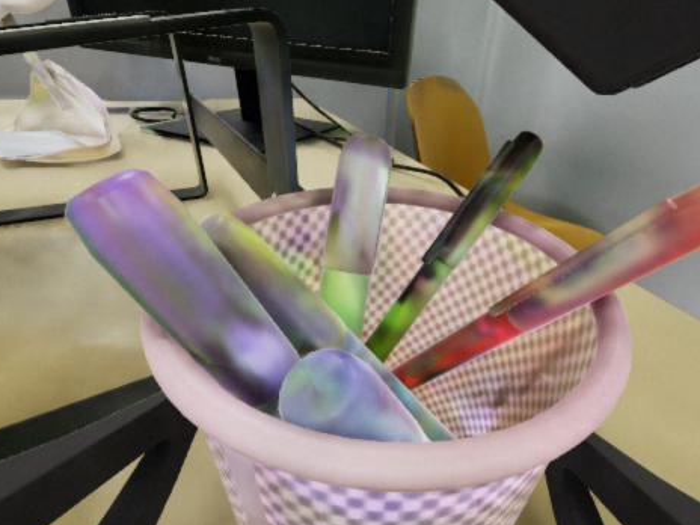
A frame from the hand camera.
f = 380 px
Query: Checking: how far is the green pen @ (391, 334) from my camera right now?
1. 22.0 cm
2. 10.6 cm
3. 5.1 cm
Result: 2.
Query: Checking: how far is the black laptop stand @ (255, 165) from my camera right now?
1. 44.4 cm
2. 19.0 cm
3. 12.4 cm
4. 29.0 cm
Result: 2.
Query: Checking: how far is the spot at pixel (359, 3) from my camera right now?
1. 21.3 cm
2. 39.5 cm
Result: 2.
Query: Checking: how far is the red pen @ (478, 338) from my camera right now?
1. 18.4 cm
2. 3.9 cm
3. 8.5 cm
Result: 3.
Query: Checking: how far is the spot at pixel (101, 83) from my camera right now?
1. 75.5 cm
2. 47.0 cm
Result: 1.
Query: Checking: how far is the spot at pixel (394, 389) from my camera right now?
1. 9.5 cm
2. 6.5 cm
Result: 1.
